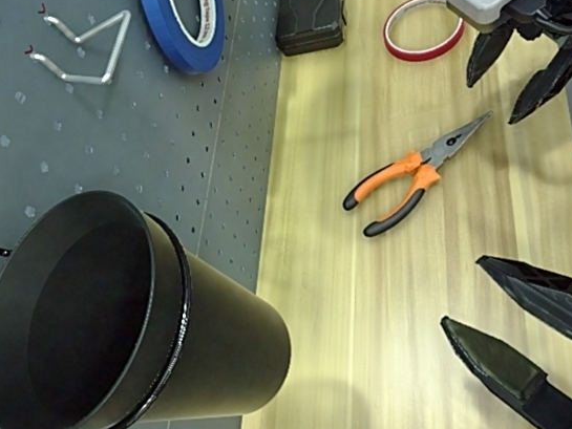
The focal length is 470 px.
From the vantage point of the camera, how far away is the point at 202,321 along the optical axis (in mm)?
163

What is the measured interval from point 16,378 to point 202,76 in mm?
292

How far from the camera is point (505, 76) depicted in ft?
1.607

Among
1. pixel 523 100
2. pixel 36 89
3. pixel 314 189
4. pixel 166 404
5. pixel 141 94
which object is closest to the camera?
pixel 166 404

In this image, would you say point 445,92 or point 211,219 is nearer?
point 211,219

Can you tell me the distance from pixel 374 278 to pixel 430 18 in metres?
0.313

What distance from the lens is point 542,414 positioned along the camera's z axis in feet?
0.761

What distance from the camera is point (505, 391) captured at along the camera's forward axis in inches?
9.24

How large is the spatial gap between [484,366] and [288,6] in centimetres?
48.8

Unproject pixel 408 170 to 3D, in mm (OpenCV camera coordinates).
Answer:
(119, -43, 467)

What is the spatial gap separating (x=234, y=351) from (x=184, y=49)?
0.775 feet

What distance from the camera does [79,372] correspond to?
0.188 m

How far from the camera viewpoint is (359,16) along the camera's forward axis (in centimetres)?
58.8

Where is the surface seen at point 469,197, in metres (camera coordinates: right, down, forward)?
(0.170, -0.016, 0.451)

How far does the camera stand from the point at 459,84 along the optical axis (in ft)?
1.651

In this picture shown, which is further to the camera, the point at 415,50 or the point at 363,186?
the point at 415,50

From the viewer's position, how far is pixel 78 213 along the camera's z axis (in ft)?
0.578
